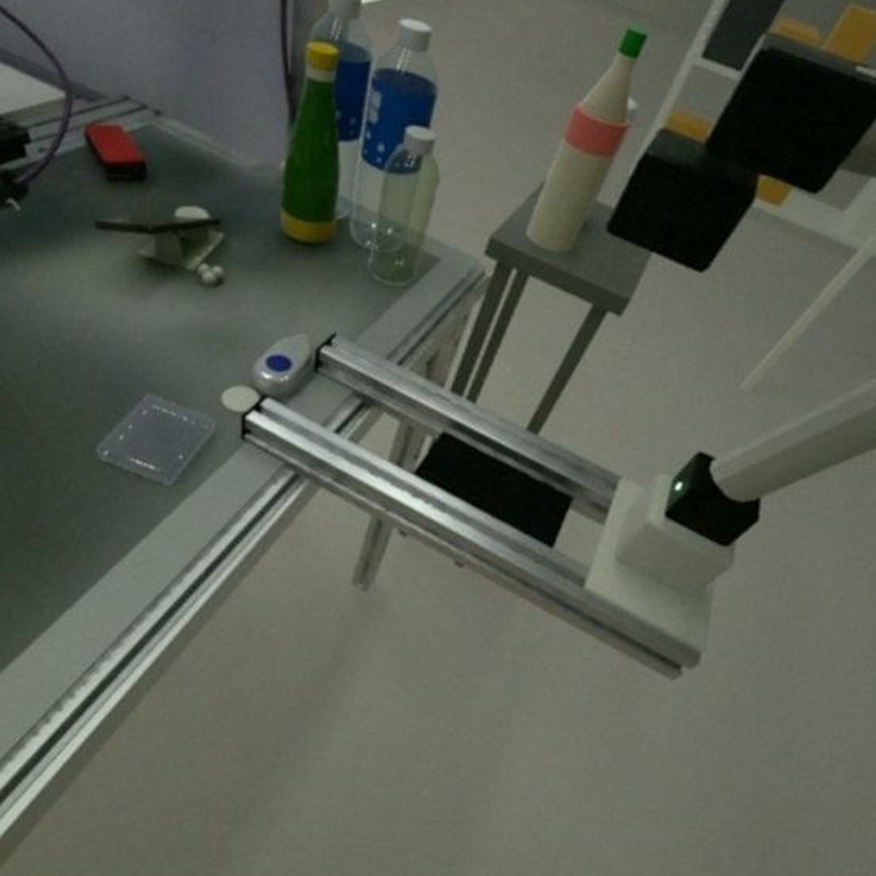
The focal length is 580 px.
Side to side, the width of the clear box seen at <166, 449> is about 5.7 centimetres.
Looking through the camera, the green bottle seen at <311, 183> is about 57.9 centimetres away.
